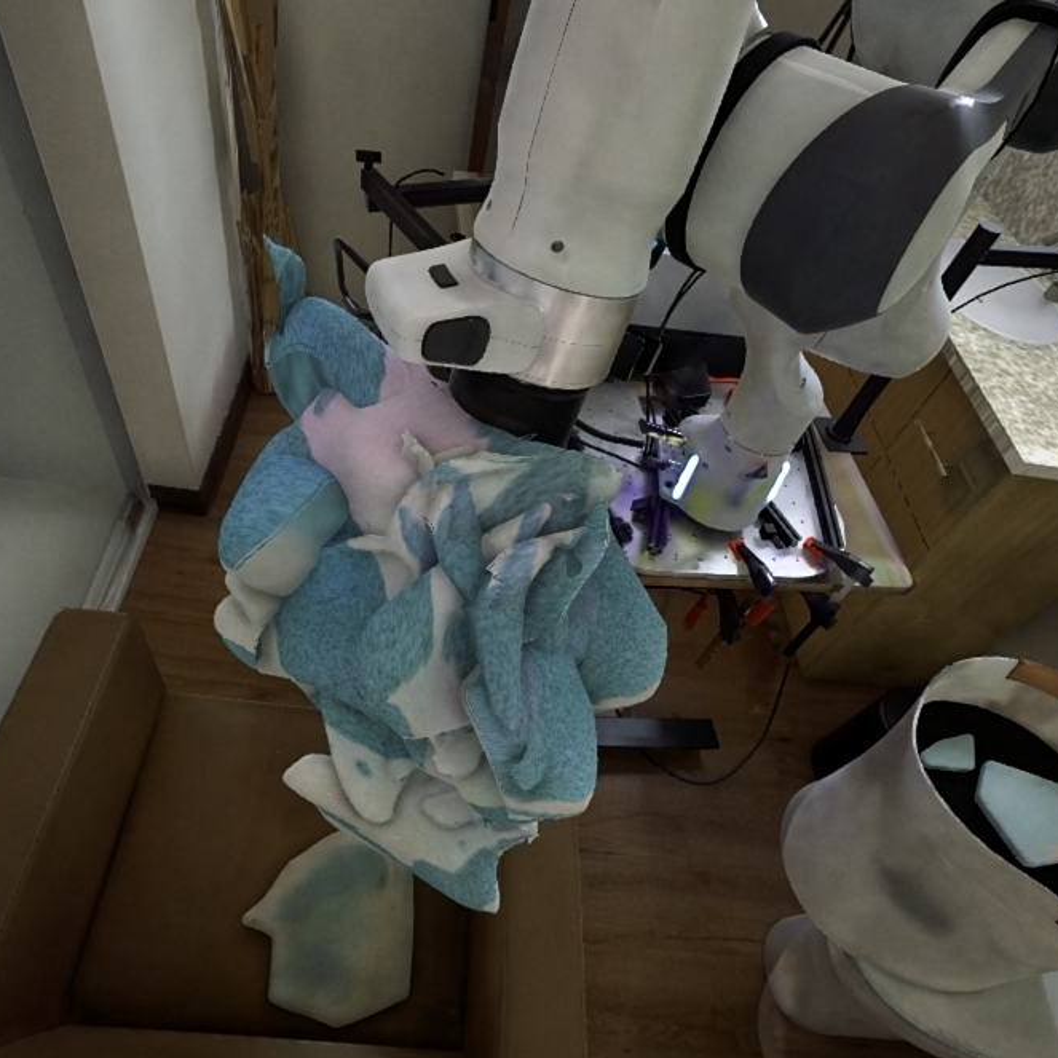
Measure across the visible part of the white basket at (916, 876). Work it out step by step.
Actual size ≈ 45.0 cm
Opposite edges: (974, 657), (1031, 976)
Size in pixels = √((1031 − 974)² + (976 − 657)²) = 324 px
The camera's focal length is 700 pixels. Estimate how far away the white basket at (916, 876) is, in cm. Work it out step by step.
Depth = focal length × actual size ÷ size in pixels = 700 × 45.0 ÷ 324 = 97.2 cm
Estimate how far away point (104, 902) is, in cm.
102.6
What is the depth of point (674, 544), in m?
1.083
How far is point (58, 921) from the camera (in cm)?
91.4
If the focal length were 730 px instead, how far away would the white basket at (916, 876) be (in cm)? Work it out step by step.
Depth = focal length × actual size ÷ size in pixels = 730 × 45.0 ÷ 324 = 101.4 cm
